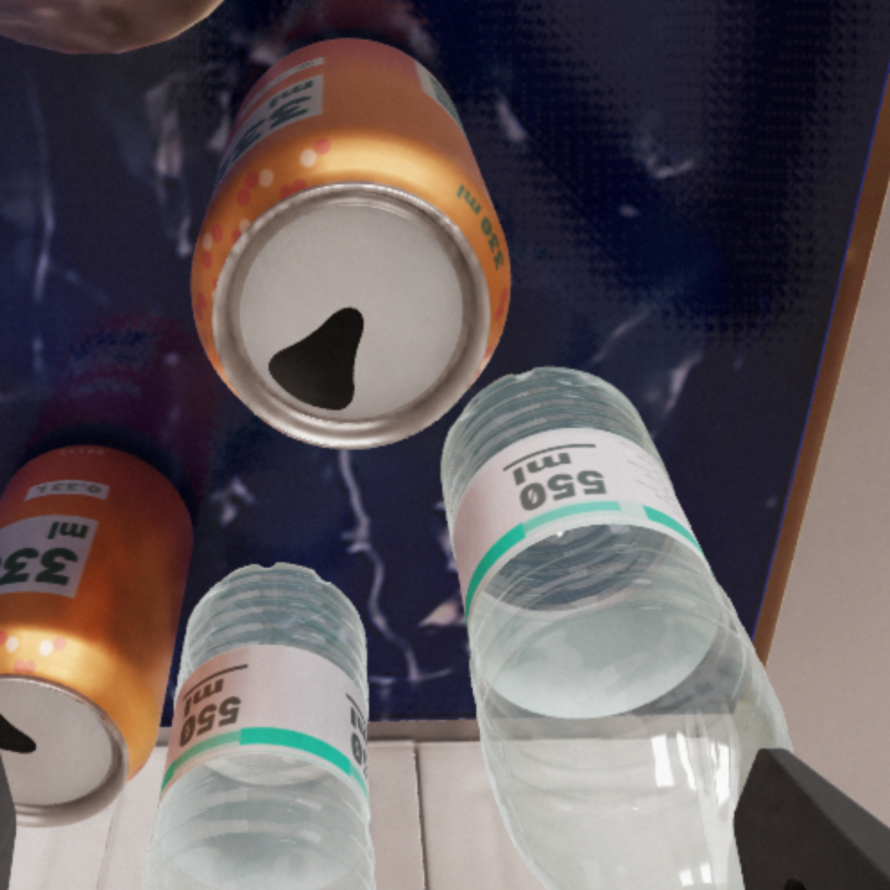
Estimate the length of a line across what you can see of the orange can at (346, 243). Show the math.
Real span ≈ 6.2 cm
Opposite edges: (209, 202), (509, 293)
Span in the image = √((509 − 209)² + (293 − 202)²) = 313 px
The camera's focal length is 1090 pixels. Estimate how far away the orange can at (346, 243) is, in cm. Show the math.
Distance = focal length × real span ÷ span in the image = 1090 × 6.2 ÷ 313 = 21.6 cm
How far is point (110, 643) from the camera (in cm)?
28.4
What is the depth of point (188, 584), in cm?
39.5
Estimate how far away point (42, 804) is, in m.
0.304
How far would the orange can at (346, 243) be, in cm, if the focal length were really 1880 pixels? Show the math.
Distance = focal length × real span ÷ span in the image = 1880 × 6.2 ÷ 313 = 37.2 cm
